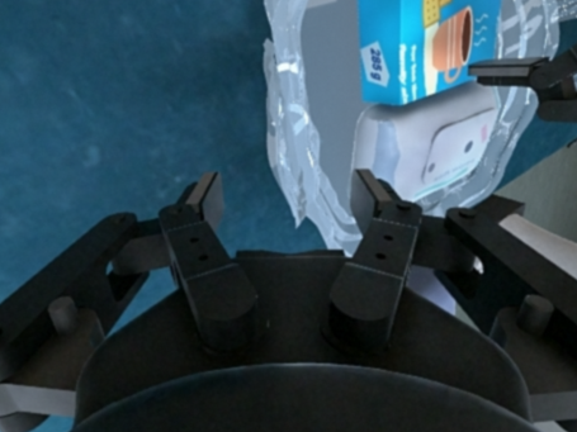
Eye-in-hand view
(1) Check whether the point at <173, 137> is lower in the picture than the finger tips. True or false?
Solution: False
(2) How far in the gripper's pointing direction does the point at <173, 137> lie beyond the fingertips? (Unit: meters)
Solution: Approx. 0.102 m
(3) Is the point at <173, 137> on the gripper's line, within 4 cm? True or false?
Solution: False
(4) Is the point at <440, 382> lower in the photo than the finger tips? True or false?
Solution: True
